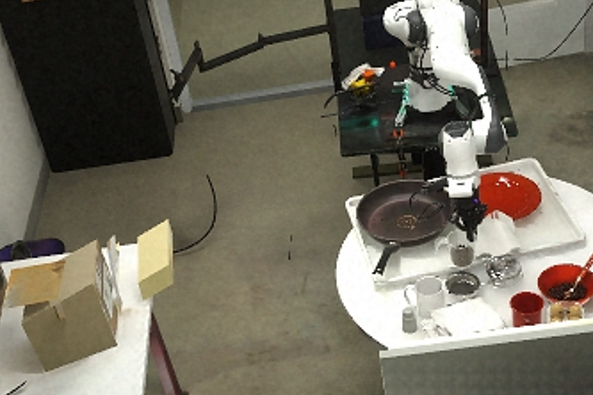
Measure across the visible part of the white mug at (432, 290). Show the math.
True span ≈ 10.5 cm
Edges: (415, 305), (443, 281)
Apparent span = sqrt((443 - 415)^2 + (305 - 281)^2) = 37 px
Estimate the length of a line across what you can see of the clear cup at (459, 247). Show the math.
True span ≈ 11.7 cm
Edges: (434, 241), (475, 252)
Apparent span = sqrt((475 - 434)^2 + (252 - 241)^2) = 42 px
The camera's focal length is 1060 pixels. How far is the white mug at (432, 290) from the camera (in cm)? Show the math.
Depth = focal length * true span / apparent span = 1060 * 10.5 / 37 = 300.8 cm
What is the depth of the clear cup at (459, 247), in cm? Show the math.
Depth = focal length * true span / apparent span = 1060 * 11.7 / 42 = 295.3 cm
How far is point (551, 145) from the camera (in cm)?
477.7
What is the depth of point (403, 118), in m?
3.64
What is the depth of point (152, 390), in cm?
398.0
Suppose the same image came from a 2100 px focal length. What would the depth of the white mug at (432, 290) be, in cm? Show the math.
Depth = focal length * true span / apparent span = 2100 * 10.5 / 37 = 595.9 cm
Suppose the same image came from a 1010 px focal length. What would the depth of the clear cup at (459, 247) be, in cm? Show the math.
Depth = focal length * true span / apparent span = 1010 * 11.7 / 42 = 281.4 cm
